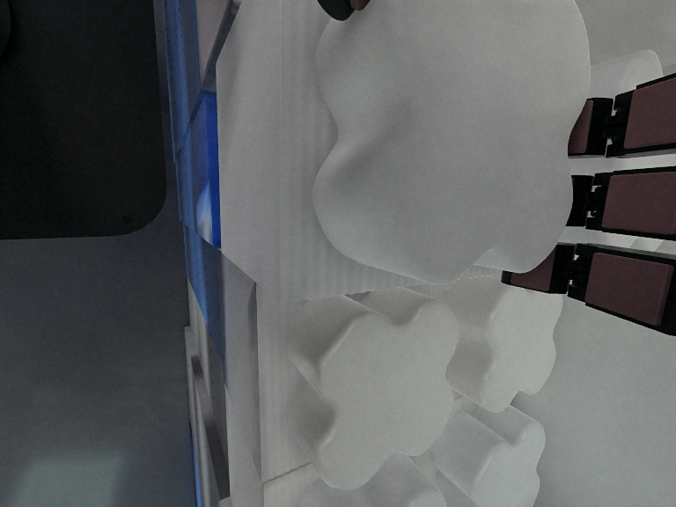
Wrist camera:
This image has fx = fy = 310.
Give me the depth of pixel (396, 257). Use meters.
0.105 m.
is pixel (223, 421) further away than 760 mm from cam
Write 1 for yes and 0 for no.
0
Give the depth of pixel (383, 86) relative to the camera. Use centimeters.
10.4 cm.
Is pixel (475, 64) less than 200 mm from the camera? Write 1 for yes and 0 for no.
1
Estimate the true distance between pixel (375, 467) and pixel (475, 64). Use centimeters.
22.8 cm.
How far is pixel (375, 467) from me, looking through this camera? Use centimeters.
20.3 cm.
